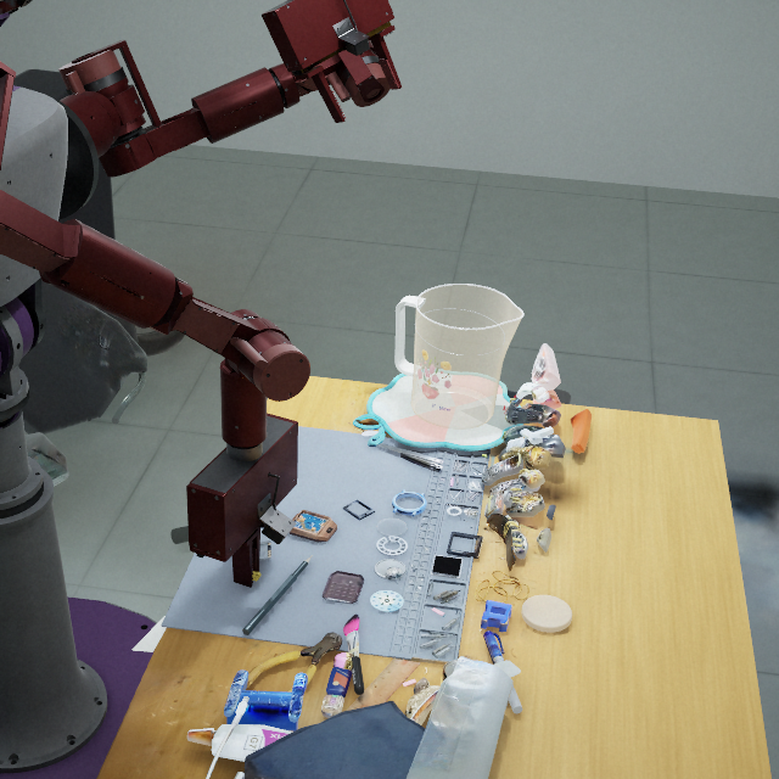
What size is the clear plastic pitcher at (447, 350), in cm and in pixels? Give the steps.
Real size: about 19.5 cm
Edge pixels: (426, 421), (468, 283)
Size in pixels = sqrt((468 - 426)^2 + (421 - 283)^2) = 144 px
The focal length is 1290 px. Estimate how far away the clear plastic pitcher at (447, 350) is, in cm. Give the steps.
Distance from the camera = focal length * real size / size in pixels = 1290 * 19.5 / 144 = 174.7 cm
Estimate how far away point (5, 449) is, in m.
1.727
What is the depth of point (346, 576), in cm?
145.0
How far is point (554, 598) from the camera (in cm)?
142.5
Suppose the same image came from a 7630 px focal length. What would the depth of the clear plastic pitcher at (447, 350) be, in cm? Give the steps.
Distance from the camera = focal length * real size / size in pixels = 7630 * 19.5 / 144 = 1033.2 cm
